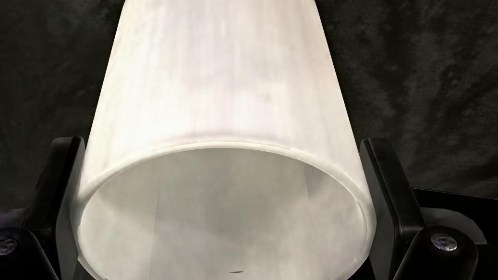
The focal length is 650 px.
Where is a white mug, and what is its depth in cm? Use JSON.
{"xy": [188, 192], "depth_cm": 19.9}
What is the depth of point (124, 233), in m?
0.176
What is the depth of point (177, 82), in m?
0.142
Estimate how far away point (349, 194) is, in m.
0.162
